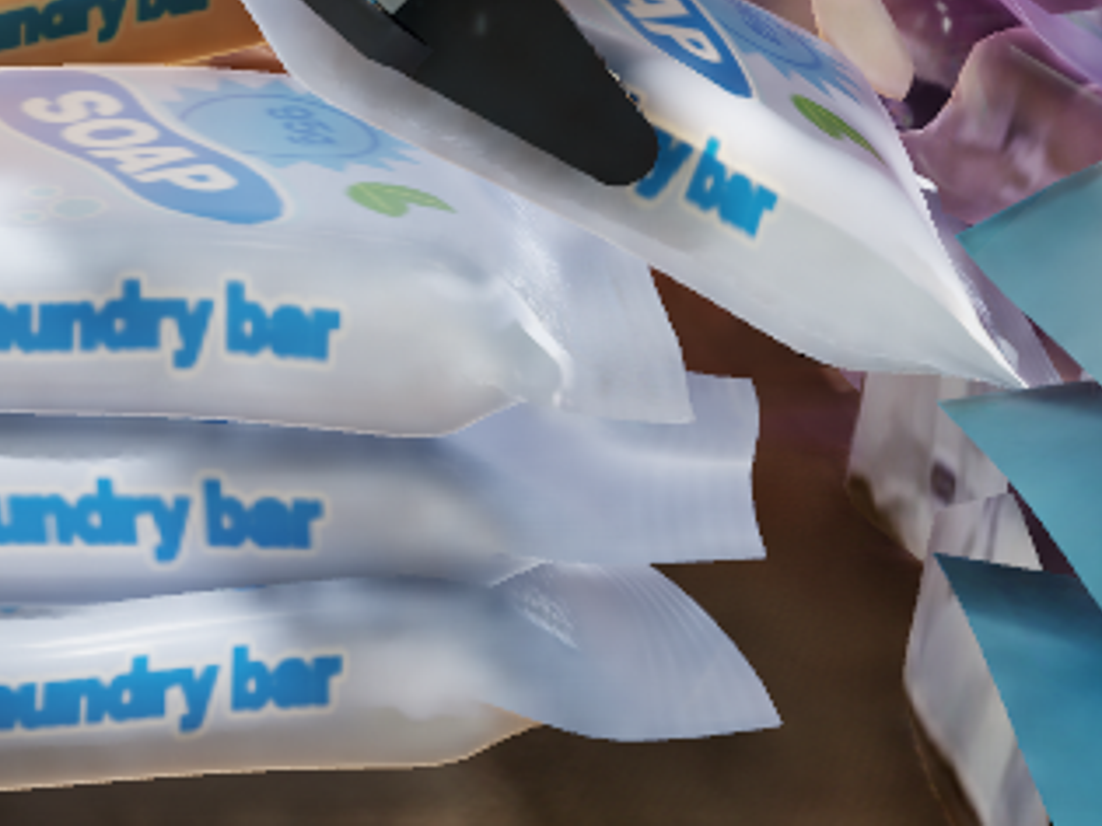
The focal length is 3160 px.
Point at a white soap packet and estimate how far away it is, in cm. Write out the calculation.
Position in the image: (435, 666)
Opposite edges: (327, 581), (340, 765)
Apparent span = √((340 - 327)² + (765 - 581)²) = 184 px
Physical span ≈ 2.2 cm
Distance from the camera = focal length × physical span / apparent span = 3160 × 2.2 / 184 = 37.8 cm
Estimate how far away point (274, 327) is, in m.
0.363
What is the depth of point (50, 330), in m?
0.359
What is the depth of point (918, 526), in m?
0.427
